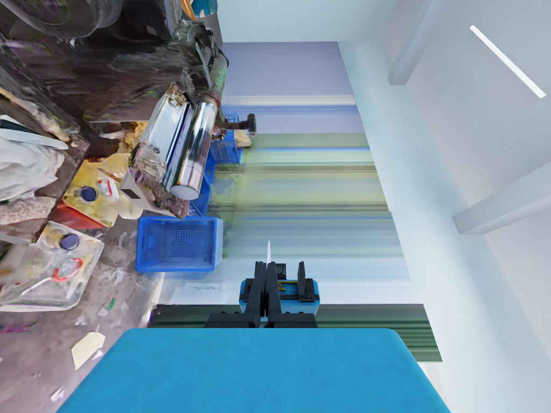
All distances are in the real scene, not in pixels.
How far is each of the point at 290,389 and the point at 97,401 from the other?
68mm

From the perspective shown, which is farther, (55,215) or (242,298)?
(55,215)

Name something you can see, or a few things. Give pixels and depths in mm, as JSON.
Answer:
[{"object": "empty blue plastic basket", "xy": [171, 241], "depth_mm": 1857}]

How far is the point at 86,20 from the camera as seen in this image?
0.775 feet

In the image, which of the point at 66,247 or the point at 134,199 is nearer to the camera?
the point at 134,199

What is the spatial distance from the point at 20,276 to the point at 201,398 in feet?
2.690

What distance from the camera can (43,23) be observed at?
0.788 feet

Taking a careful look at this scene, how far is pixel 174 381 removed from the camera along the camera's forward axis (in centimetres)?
7.7

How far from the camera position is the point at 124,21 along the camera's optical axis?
0.287m

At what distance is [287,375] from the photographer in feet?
0.259

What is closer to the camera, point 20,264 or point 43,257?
point 20,264

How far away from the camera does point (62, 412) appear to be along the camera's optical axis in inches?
2.67

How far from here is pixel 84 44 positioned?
0.302 metres

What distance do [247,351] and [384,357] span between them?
0.194 ft

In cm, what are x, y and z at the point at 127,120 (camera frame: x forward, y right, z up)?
(38.8, -28.7, 16.6)

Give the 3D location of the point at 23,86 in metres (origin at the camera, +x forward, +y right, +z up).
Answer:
(0.287, -0.360, 0.172)

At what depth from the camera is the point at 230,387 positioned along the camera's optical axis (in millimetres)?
75

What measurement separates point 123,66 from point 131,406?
0.401m
